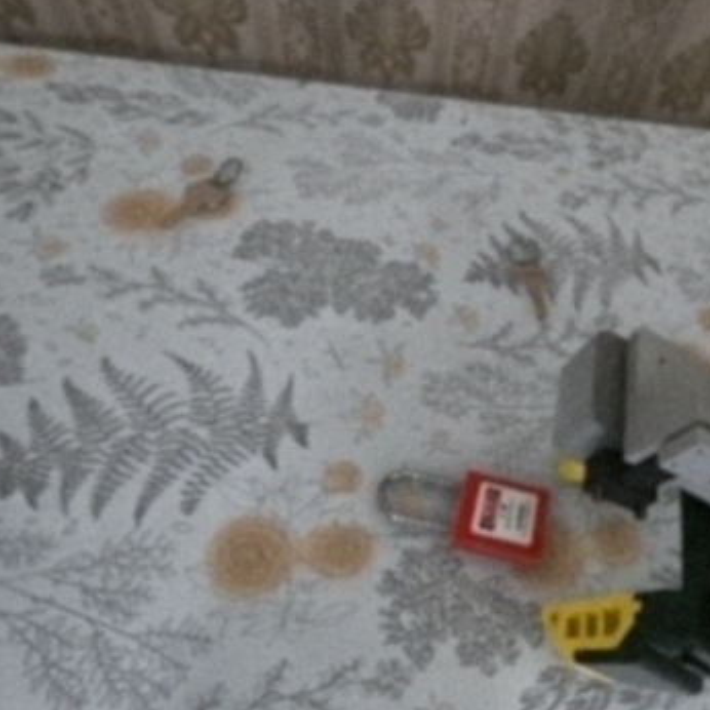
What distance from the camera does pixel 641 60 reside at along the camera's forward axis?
0.481 m

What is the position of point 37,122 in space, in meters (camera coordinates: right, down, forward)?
(-0.185, -0.138, 0.454)

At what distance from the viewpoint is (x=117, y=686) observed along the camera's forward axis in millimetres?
234

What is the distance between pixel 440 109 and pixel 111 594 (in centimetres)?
42.2

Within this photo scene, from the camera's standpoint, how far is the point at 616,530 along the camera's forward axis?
0.253m

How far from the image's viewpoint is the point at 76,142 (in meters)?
0.443

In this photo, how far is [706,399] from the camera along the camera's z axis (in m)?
0.115

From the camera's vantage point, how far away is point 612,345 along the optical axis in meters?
0.163

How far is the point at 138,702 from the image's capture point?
229 mm

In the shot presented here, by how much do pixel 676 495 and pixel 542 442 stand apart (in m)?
0.086

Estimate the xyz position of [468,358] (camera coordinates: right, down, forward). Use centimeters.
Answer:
(8.1, 0.7, 32.8)

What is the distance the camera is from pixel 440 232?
1.291ft

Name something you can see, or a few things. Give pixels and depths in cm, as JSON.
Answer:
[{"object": "red padlock", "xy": [518, 520], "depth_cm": 24.2}]

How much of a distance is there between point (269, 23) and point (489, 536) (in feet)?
1.469
